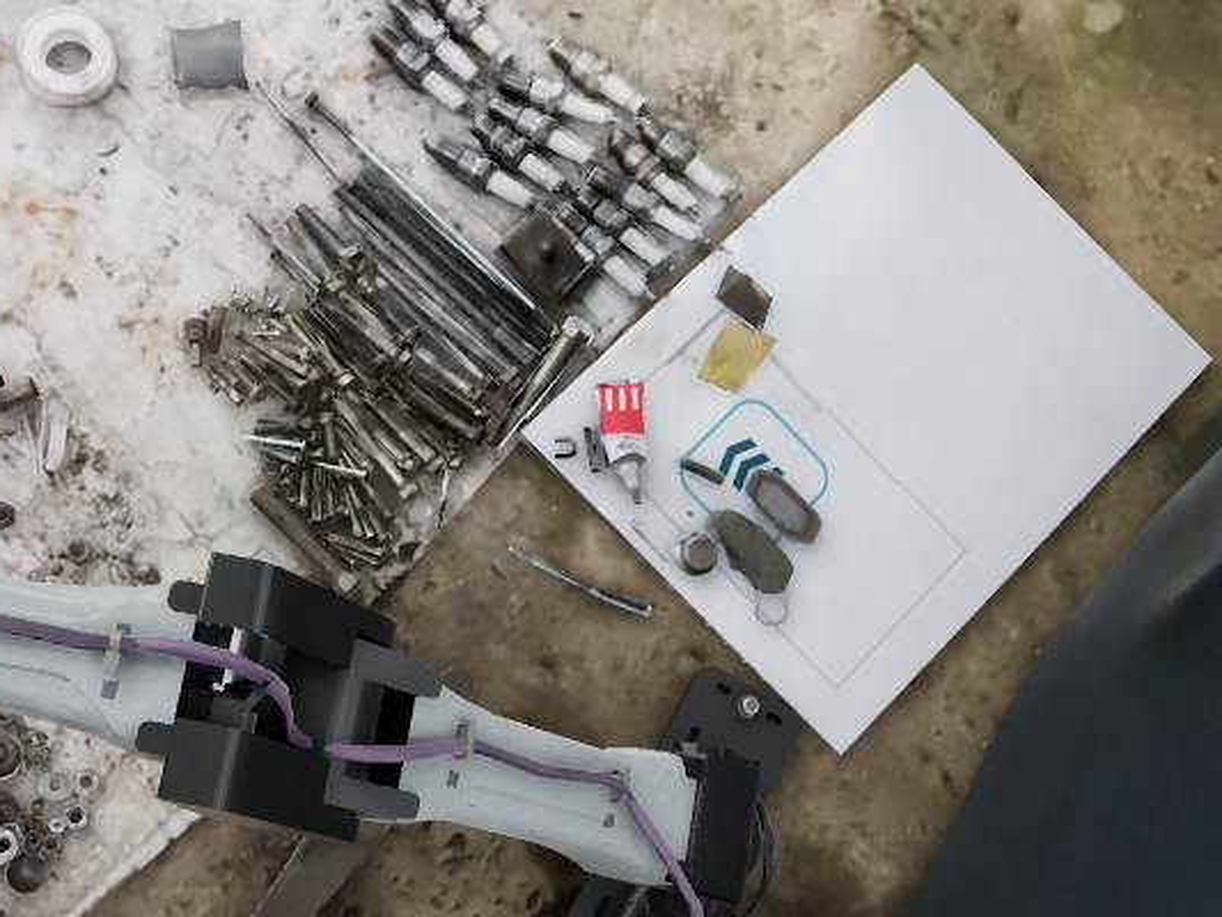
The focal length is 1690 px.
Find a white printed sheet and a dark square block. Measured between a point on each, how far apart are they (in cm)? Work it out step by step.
White printed sheet: pixel (931, 464), depth ≈ 104.0 cm
Dark square block: pixel (551, 246), depth ≈ 101.4 cm
Offset in the image plane ≈ 26.9 cm
Depth offset = 104.0 - 101.4 = 2.6 cm
Straight-line distance = √(offset in the image plane² + depth offset²) = √(26.9² + 2.6²) = 27.0 cm
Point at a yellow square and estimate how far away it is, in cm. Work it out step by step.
Pixel: (737, 361)
Opposite edges: (721, 387), (751, 328)
Size in pixels = √((751 - 721)² + (387 - 328)²) = 66 px
True size ≈ 4.2 cm
Distance from the camera = focal length · true size / size in pixels = 1690 · 4.2 / 66 = 107.5 cm
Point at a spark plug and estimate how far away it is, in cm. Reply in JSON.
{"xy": [464, 17], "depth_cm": 104.0}
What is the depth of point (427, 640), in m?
0.981
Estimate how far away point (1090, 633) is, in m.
0.993
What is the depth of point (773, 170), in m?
1.072
